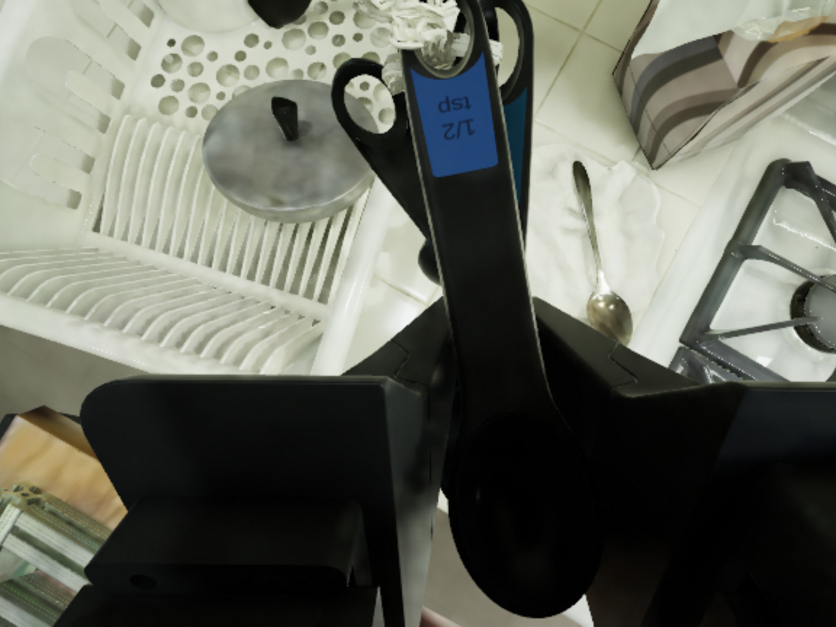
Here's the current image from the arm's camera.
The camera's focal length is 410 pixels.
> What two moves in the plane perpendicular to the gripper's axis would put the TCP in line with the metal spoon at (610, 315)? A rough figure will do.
Right: 14 centimetres, down: 14 centimetres
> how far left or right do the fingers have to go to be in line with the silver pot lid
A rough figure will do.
Left: 17 centimetres
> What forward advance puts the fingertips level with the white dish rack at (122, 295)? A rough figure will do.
19 centimetres
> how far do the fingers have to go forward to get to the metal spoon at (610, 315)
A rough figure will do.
25 centimetres
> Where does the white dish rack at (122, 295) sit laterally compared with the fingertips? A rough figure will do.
Left: 27 centimetres
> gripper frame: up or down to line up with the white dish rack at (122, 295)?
Down
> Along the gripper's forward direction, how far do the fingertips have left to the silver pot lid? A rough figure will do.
28 centimetres
